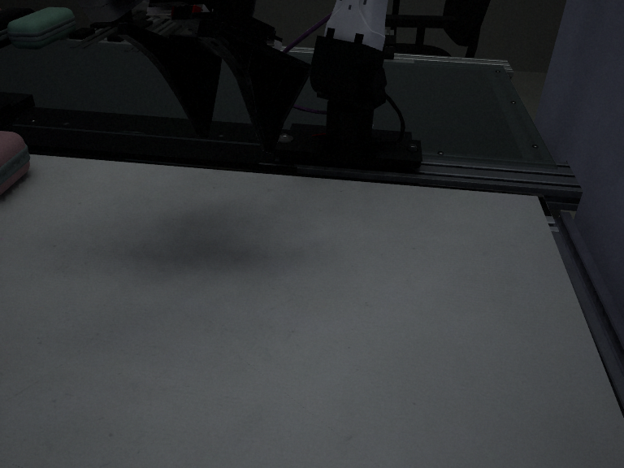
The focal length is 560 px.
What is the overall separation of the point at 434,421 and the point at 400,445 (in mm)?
35

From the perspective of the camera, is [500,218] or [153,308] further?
[500,218]

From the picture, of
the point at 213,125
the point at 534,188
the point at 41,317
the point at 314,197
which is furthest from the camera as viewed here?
the point at 213,125

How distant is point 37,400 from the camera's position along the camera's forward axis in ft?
1.338

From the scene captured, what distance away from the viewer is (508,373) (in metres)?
0.443

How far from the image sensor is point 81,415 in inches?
15.67

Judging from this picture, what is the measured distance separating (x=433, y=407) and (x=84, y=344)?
283 mm

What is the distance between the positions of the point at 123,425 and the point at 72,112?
63.8cm

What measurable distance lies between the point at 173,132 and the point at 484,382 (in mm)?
582

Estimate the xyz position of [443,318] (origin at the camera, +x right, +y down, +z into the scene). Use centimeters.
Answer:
(11.7, 7.6, 49.6)

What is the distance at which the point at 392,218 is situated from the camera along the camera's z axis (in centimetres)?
63.7

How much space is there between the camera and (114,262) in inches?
21.74

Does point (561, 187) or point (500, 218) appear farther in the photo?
point (561, 187)

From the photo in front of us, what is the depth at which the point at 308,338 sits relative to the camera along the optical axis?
0.470 m

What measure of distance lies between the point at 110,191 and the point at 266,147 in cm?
28.6

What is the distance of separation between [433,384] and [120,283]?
0.978 feet

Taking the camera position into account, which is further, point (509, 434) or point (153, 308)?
point (153, 308)

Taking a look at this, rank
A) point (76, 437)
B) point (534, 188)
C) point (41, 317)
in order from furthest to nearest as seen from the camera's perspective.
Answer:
1. point (534, 188)
2. point (41, 317)
3. point (76, 437)

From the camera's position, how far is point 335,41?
2.172 ft

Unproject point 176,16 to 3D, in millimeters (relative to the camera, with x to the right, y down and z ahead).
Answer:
(-102, -163, 418)

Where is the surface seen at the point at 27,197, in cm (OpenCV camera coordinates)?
(-33.6, -4.4, 65.6)

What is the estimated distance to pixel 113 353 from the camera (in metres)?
0.450

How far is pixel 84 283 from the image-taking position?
1.720 ft
